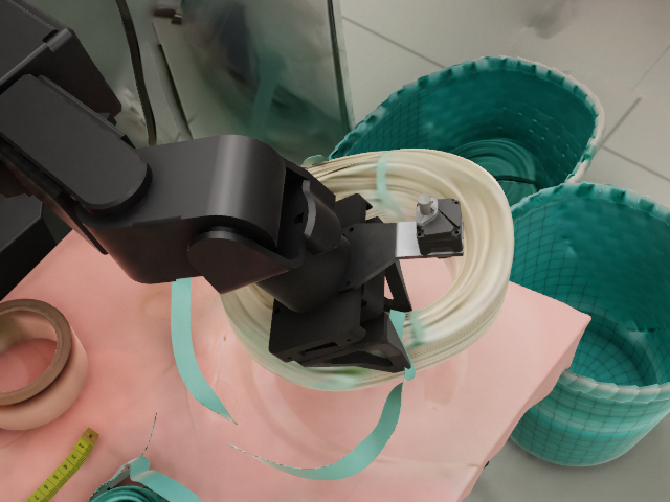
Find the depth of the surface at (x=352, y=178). 28.7 inches.
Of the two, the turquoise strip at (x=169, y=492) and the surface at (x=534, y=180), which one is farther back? The surface at (x=534, y=180).
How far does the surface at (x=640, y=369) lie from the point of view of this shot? 44.2 inches.
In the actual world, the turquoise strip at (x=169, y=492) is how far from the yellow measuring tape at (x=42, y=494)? 5.6 inches.
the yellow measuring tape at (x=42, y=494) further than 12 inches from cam Yes.
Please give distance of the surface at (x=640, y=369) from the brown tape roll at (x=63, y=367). 26.2 inches.
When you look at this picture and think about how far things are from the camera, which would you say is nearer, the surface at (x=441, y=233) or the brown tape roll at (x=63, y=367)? The surface at (x=441, y=233).
